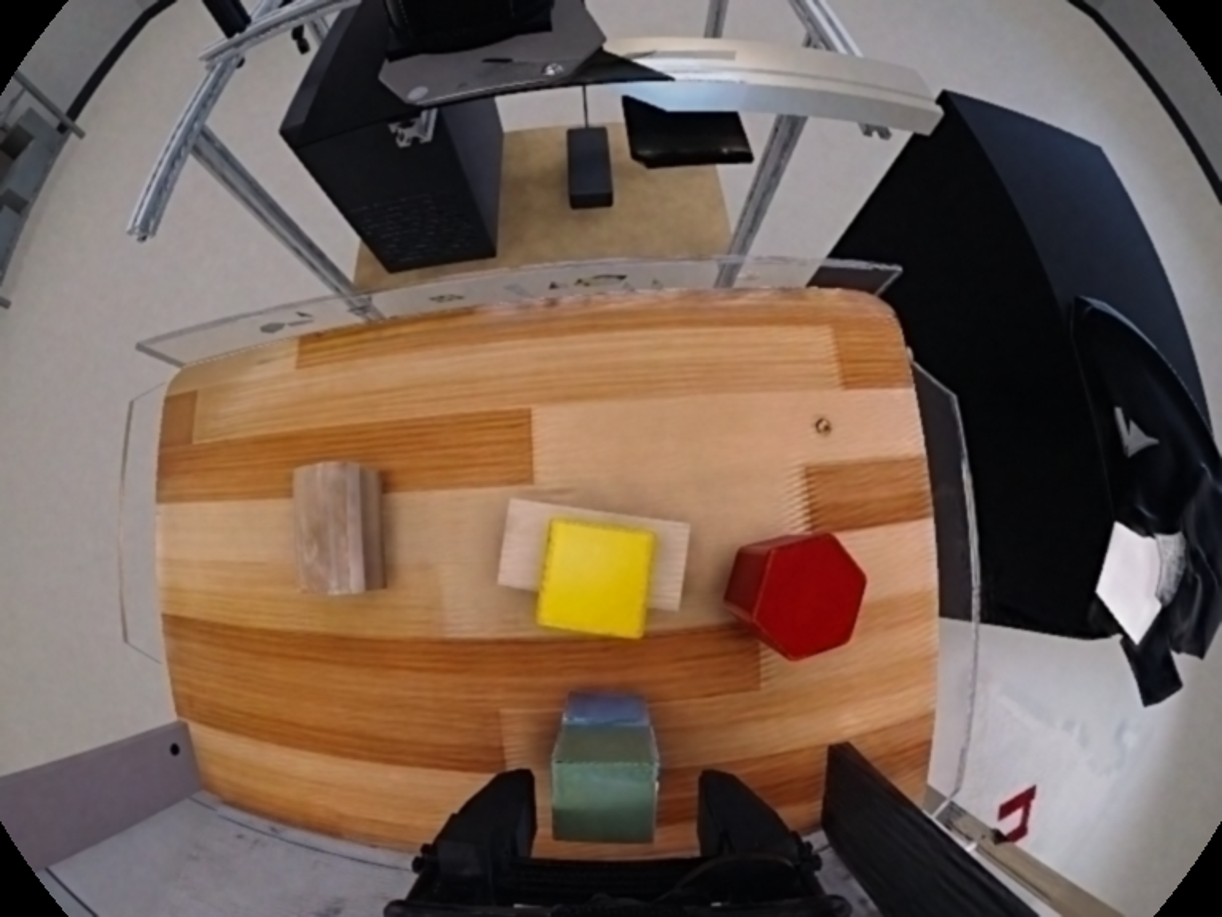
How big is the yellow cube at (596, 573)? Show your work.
True size ≈ 2.9 cm
Endpoints: (588, 633), (603, 525)
Size in the image = sqrt((603 - 588)^2 + (633 - 525)^2) = 109 px
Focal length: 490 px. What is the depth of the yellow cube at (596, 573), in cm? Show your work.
Distance = focal length * true size / size in the image = 490 * 2.9 / 109 = 13.0 cm
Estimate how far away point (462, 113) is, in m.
0.410
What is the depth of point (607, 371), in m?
0.196
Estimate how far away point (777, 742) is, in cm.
17.1
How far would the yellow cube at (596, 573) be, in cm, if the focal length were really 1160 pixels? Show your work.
Distance = focal length * true size / size in the image = 1160 * 2.9 / 109 = 30.9 cm
